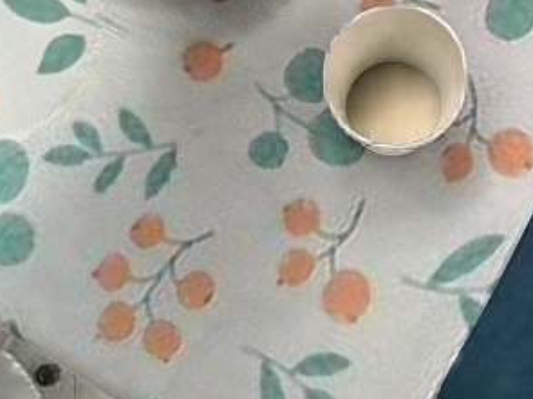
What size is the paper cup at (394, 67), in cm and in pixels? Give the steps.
Physical size ≈ 7.3 cm
Edge pixels: (394, 4), (394, 149)
Size in the image = 149 - 4 = 145 px
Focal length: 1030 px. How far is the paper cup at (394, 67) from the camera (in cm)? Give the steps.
Distance = focal length × physical size / size in the image = 1030 × 7.3 / 145 = 51.9 cm
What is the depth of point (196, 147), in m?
0.578
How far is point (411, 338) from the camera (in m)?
0.562
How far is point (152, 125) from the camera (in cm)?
57.9
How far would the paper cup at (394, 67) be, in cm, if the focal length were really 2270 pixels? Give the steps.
Distance = focal length × physical size / size in the image = 2270 × 7.3 / 145 = 114.3 cm
